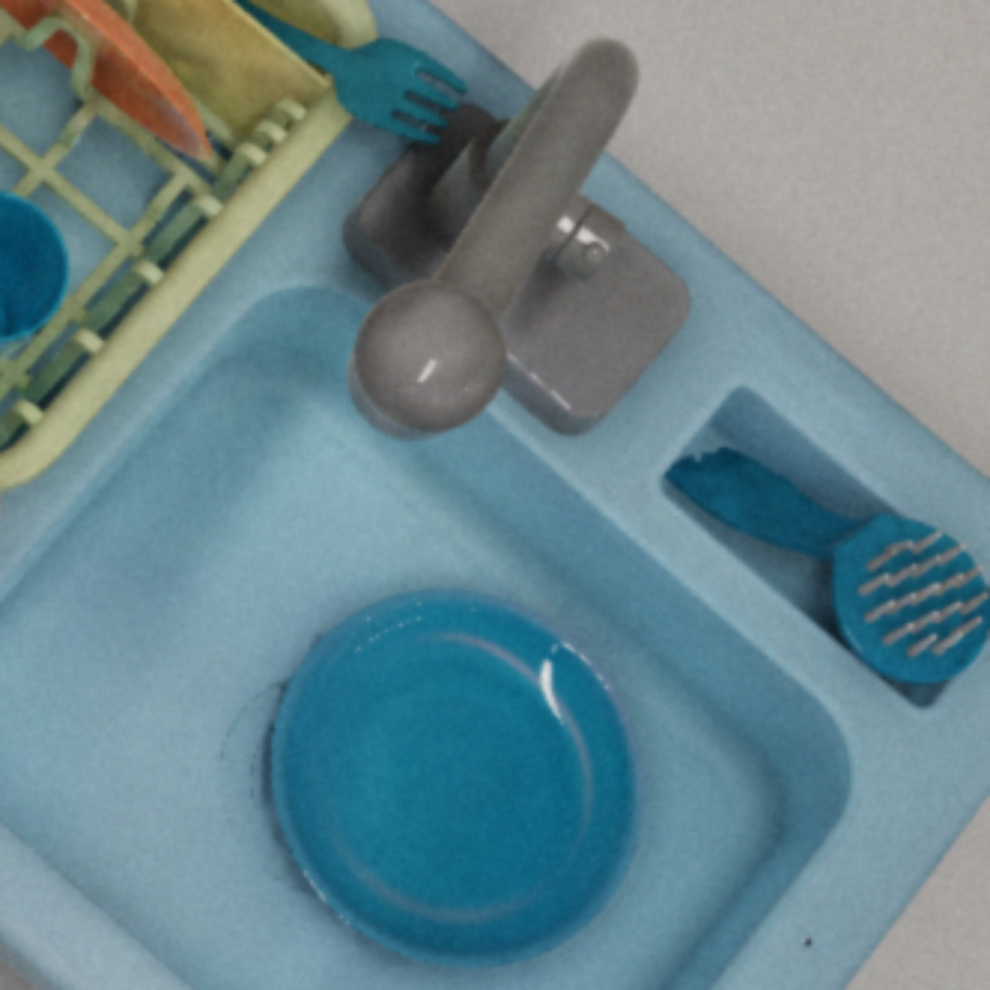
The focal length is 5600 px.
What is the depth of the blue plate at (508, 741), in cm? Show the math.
Real size: about 10.0 cm
Edges: (320, 641), (595, 916)
Size in the image = sqrt((595 - 320)^2 + (916 - 641)^2) = 389 px
Distance from the camera = focal length * real size / size in the image = 5600 * 10.0 / 389 = 144.0 cm
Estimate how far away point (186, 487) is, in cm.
147.4
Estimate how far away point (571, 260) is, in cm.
140.2
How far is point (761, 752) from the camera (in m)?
1.468
